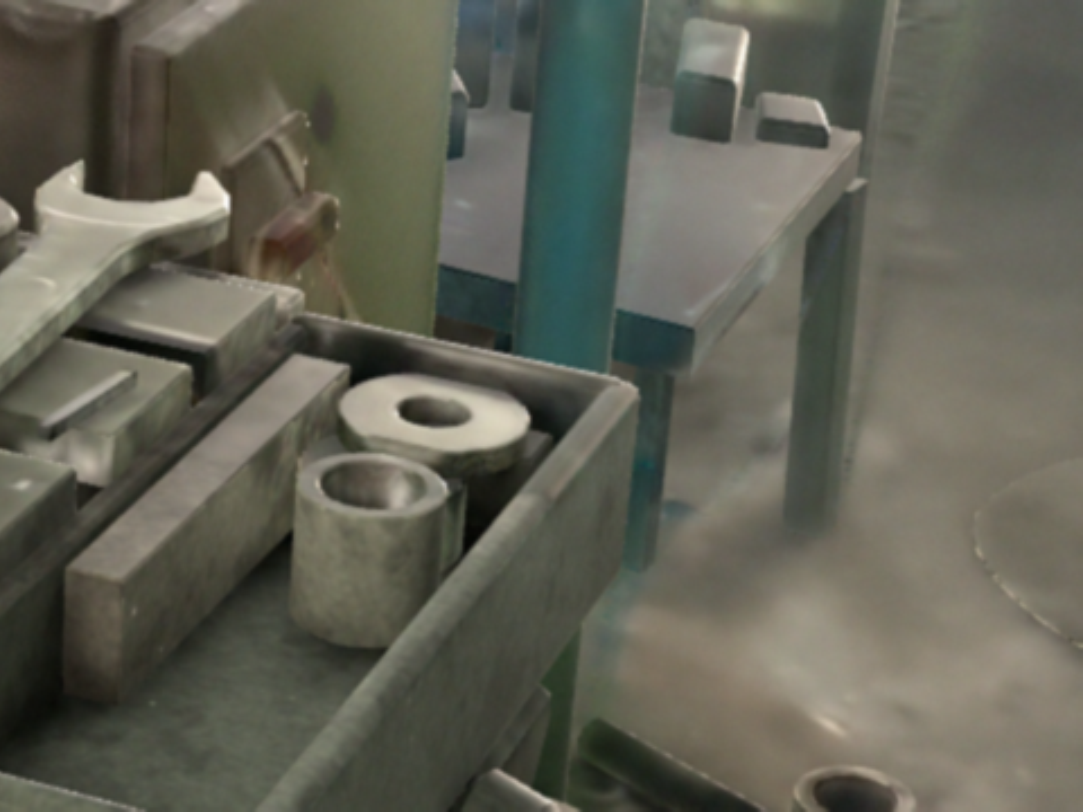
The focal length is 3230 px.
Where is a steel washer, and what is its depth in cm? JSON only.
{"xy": [377, 407], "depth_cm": 77.4}
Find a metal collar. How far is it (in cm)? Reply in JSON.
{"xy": [341, 580], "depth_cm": 71.6}
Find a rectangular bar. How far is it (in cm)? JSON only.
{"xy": [129, 621], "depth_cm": 68.7}
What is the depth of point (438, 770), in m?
0.677
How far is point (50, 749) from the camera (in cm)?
67.5
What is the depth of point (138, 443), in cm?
72.7
